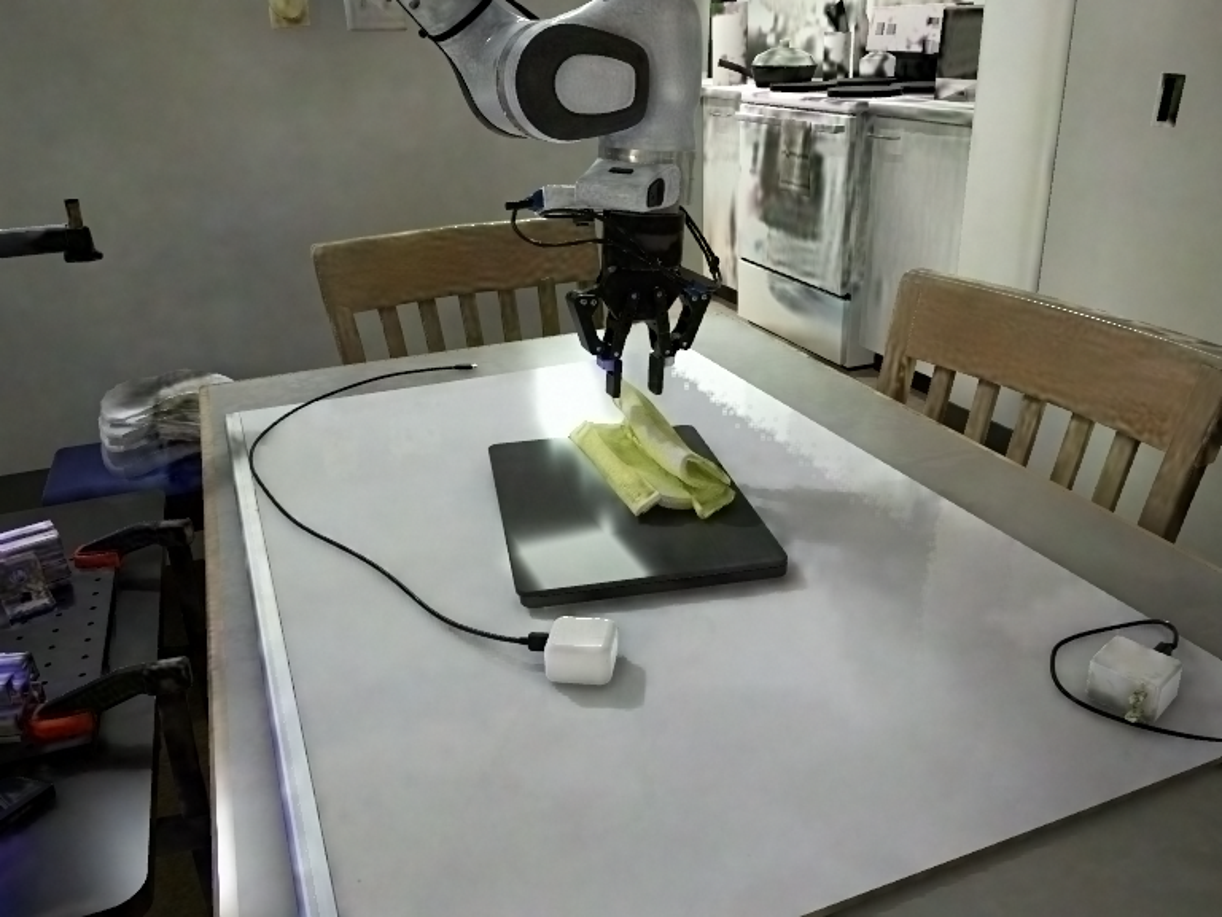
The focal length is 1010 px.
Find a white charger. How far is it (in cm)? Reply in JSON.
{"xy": [572, 647], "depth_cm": 67.3}
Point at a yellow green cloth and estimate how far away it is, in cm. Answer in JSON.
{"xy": [664, 479], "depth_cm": 91.3}
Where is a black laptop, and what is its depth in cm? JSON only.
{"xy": [541, 508], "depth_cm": 89.7}
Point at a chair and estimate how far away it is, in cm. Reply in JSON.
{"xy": [1170, 400], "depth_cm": 92.7}
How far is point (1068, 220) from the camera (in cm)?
244.8
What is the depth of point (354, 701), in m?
0.67
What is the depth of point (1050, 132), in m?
2.45
